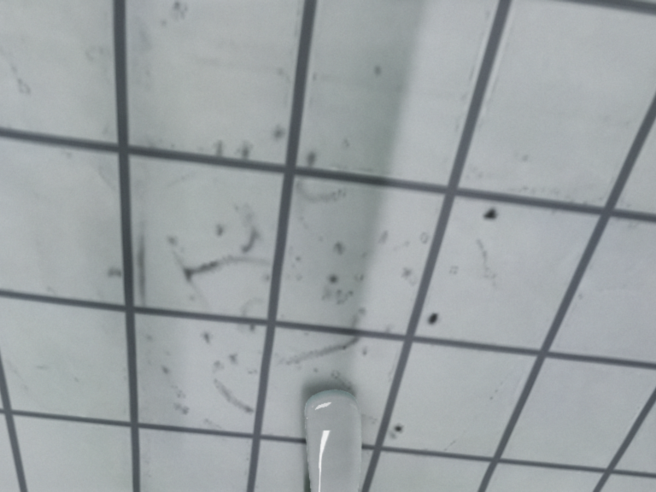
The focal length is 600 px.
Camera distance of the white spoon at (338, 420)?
Estimated at 176 mm.
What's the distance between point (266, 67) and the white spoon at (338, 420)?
It comes to 103 mm.
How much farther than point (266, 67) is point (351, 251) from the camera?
Around 26 mm deeper.
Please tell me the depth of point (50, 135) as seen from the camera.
It's roughly 138 mm from the lens.
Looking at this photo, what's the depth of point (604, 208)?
148 mm or so.
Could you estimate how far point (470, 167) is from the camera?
It's roughly 143 mm from the lens.
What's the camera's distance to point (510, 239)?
153 mm or so.
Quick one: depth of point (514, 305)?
165 mm from the camera.
